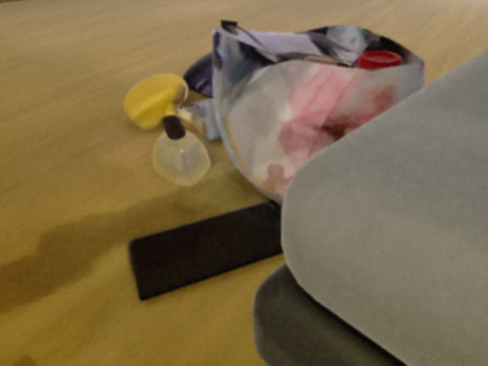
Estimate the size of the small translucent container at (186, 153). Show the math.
True span ~ 7.6 cm
Edge pixels: (160, 136), (199, 178)
Span in the image = sqrt((199 - 160)**2 + (178 - 136)**2) = 57 px
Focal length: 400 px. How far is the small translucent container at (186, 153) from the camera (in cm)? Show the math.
Depth = focal length * true span / span in the image = 400 * 7.6 / 57 = 53.3 cm
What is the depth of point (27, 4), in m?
1.573
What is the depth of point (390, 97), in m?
0.318
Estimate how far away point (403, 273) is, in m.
0.149
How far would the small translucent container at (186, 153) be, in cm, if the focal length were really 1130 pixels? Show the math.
Depth = focal length * true span / span in the image = 1130 * 7.6 / 57 = 150.7 cm
